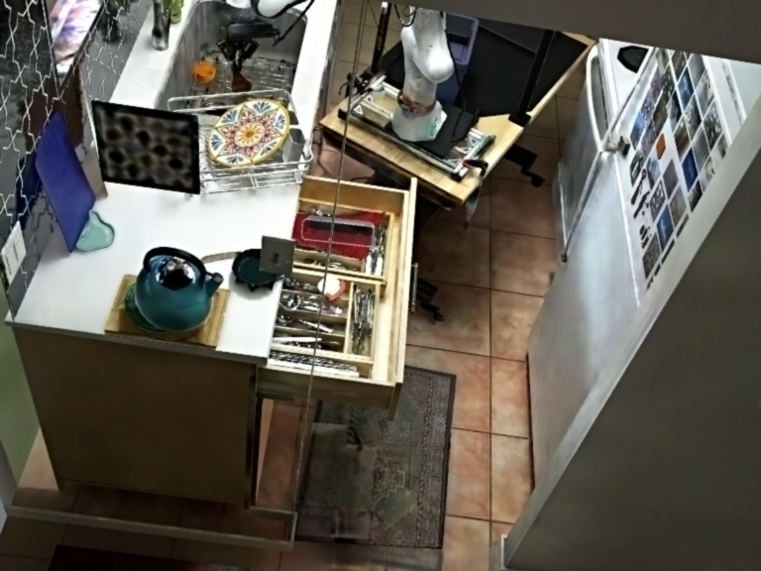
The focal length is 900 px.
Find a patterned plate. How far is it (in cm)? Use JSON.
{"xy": [234, 139], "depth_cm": 273.1}
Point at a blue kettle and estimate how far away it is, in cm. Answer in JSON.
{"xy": [163, 311], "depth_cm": 220.3}
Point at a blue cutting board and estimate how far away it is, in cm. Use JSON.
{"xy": [58, 179], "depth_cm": 235.6}
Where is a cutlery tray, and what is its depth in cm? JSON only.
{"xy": [346, 309], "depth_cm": 268.7}
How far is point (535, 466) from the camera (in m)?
3.168
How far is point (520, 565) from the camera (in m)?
2.920
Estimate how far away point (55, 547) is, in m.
2.842
